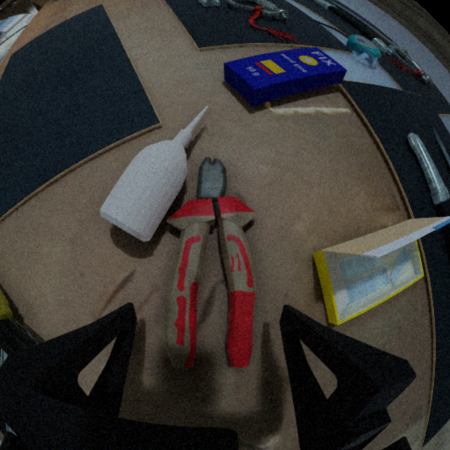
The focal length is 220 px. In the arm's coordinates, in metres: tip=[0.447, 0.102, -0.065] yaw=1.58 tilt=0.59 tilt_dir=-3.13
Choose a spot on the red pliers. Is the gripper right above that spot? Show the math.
Red pliers: pixel (234, 219)
Spot straight below the gripper: (208, 307)
Offset right in the picture ≈ 0.016 m
Offset up in the picture ≈ 0.058 m
Picture right, in the arm's axes = (cos(yaw), sin(yaw)) = (cos(1.58), sin(1.58)) = (-0.009, 1.000)
Picture up, in the arm's axes = (-sin(yaw), cos(yaw)) = (-1.000, -0.009)
Move = offset right · picture right + offset up · picture up = 0.016 · (-0.009, 1.000) + 0.058 · (-1.000, -0.009) = (-0.058, 0.015) m
Target = tip + move = (0.447, 0.102) + (-0.058, 0.015) = (0.389, 0.117) m
Length of the move = √((-0.058)² + 0.015²) = 0.060 m
Lined up (within 0.02 m)? 0.060 ≥ 0.02, so no
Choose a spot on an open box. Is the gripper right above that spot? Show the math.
Open box: pixel (328, 268)
Spot straight below the gripper: (208, 307)
Offset right in the picture ≈ 0.083 m
Offset up in the picture ≈ 0.027 m
Picture right, in the arm's axes = (cos(yaw), sin(yaw)) = (cos(1.58), sin(1.58)) = (-0.009, 1.000)
Picture up, in the arm's axes = (-sin(yaw), cos(yaw)) = (-1.000, -0.009)
Move = offset right · picture right + offset up · picture up = 0.083 · (-0.009, 1.000) + 0.027 · (-1.000, -0.009) = (-0.028, 0.083) m
Target = tip + move = (0.447, 0.102) + (-0.028, 0.083) = (0.419, 0.185) m
Length of the move = √((-0.028)² + 0.083²) = 0.088 m
Lined up (within 0.02 m)? 0.088 ≥ 0.02, so no
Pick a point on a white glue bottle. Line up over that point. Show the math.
White glue bottle: pixel (147, 178)
Spot straight below the gripper: (208, 307)
Offset right in the picture ≈ -0.037 m
Offset up in the picture ≈ 0.077 m
Picture right, in the arm's axes = (cos(yaw), sin(yaw)) = (cos(1.58), sin(1.58)) = (-0.009, 1.000)
Picture up, in the arm's axes = (-sin(yaw), cos(yaw)) = (-1.000, -0.009)
Move = offset right · picture right + offset up · picture up = -0.037 · (-0.009, 1.000) + 0.077 · (-1.000, -0.009) = (-0.077, -0.038) m
Target = tip + move = (0.447, 0.102) + (-0.077, -0.038) = (0.370, 0.064) m
Length of the move = √((-0.077)² + (-0.038)²) = 0.086 m
Lined up to begin with (within 0.02 m)? 0.086 ≥ 0.02, so no
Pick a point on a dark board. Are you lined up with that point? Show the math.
Dark board: pixel (90, 89)
Spot straight below the gripper: (208, 307)
Offset right in the picture ≈ -0.136 m
Offset up in the picture ≈ 0.218 m
Picture right, in the arm's axes = (cos(yaw), sin(yaw)) = (cos(1.58), sin(1.58)) = (-0.009, 1.000)
Picture up, in the arm's axes = (-sin(yaw), cos(yaw)) = (-1.000, -0.009)
Move = offset right · picture right + offset up · picture up = -0.136 · (-0.009, 1.000) + 0.218 · (-1.000, -0.009) = (-0.217, -0.138) m
Target = tip + move = (0.447, 0.102) + (-0.217, -0.138) = (0.230, -0.036) m
Length of the move = √((-0.217)² + (-0.138)²) = 0.257 m
Lined up (within 0.02 m)? 0.257 ≥ 0.02, so no
